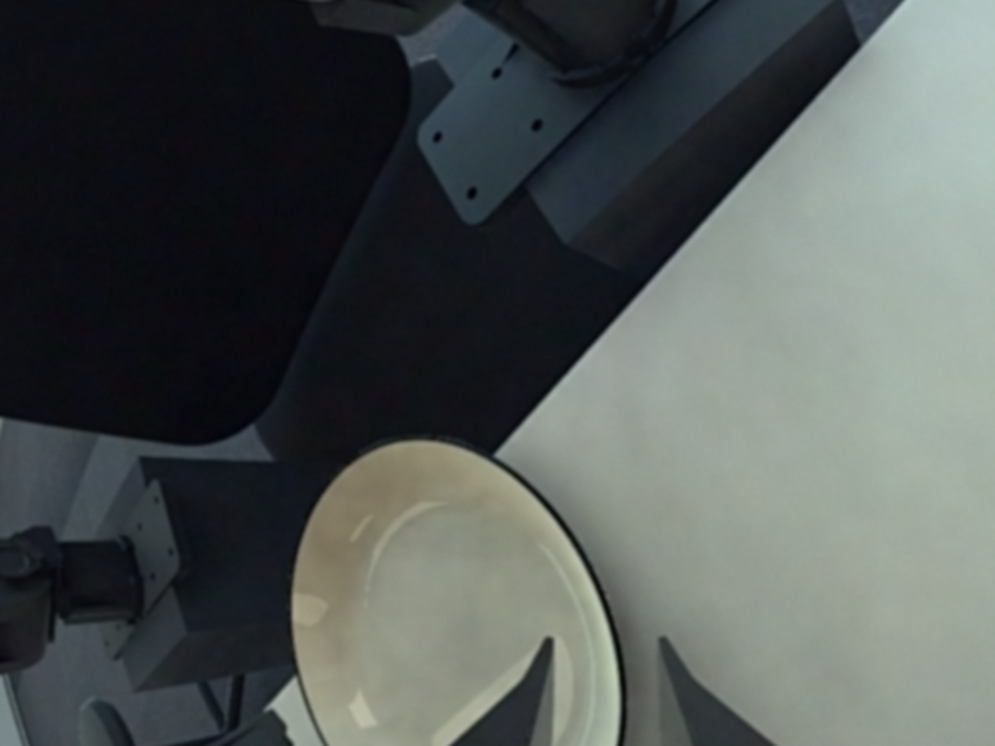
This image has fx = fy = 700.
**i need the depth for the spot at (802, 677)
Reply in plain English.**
The spot at (802, 677) has a depth from the camera of 212 millimeters.

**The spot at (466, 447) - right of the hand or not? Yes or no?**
no

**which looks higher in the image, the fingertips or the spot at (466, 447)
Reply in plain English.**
In the image, the spot at (466, 447) appears higher than the fingertips.

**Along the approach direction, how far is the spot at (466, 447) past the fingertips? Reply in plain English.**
The axial distance from the jaws to the spot at (466, 447) is 53 millimeters.

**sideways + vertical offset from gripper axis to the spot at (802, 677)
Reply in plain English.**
To point right at the spot at (802, 677), I need to shift 67 millimeters right and 18 millimeters down.

